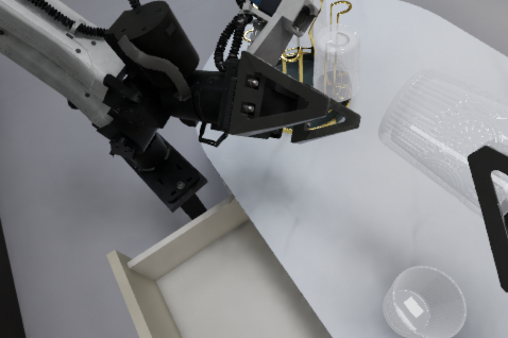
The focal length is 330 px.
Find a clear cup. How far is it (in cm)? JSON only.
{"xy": [430, 306], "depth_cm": 44.4}
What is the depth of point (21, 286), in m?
0.931
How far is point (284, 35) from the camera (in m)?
0.328
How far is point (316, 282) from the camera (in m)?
0.491
